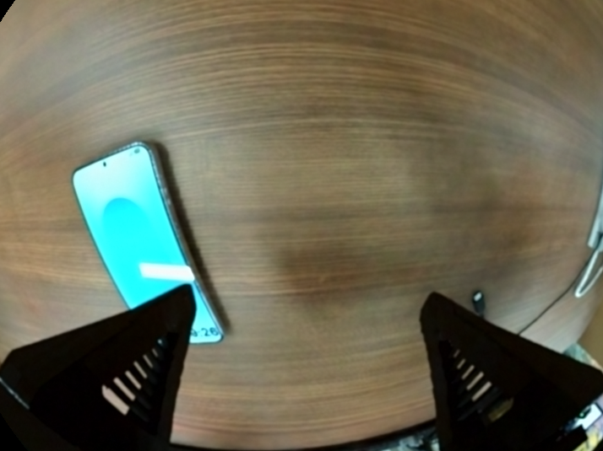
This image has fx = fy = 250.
Tell me the up/down offset of the point at (185, 30) relative to the end effector's line of sight in the wrist image.
1. down: 12.2cm
2. up: 12.2cm
2
In gripper coordinates, how is the phone offset from the fingertips?
1. right: 11.4cm / up: 1.0cm / forward: 3.7cm
2. left: 11.4cm / up: 1.0cm / forward: 3.7cm
2
How much reach is still needed along the approach axis to get level with the point at (185, 30)?
1. 51.6cm
2. 5.9cm
3. 12.2cm
4. 25.1cm
2
